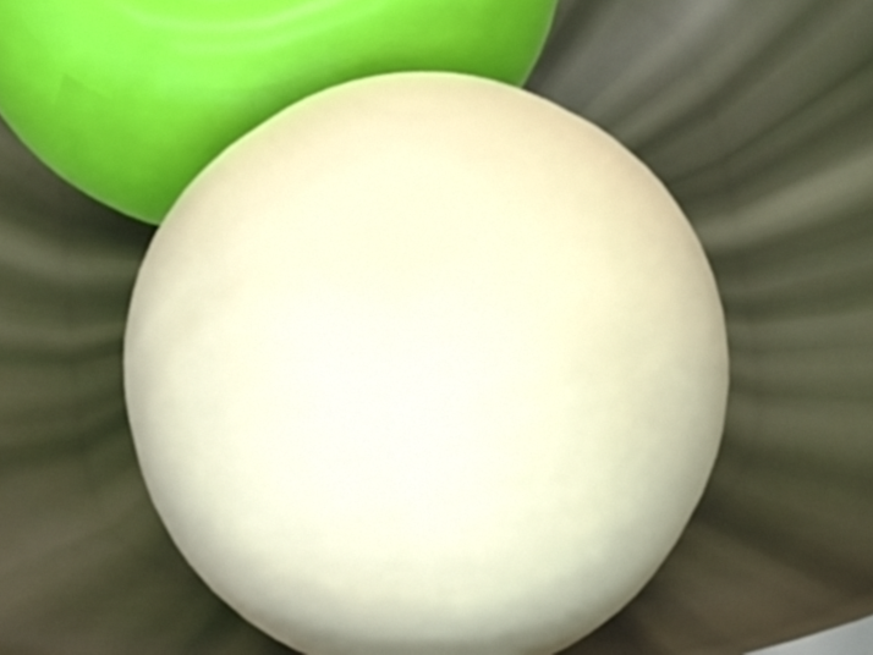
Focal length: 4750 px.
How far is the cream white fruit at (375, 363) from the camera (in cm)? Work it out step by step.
True span: about 6.7 cm
Edges: (125, 363), (728, 363)
Span in pixels = 728 - 125 = 603 px
Depth = focal length * true span / span in pixels = 4750 * 6.7 / 603 = 52.8 cm
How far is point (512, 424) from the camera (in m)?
0.505
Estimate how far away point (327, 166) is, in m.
0.520
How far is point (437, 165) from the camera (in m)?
0.518
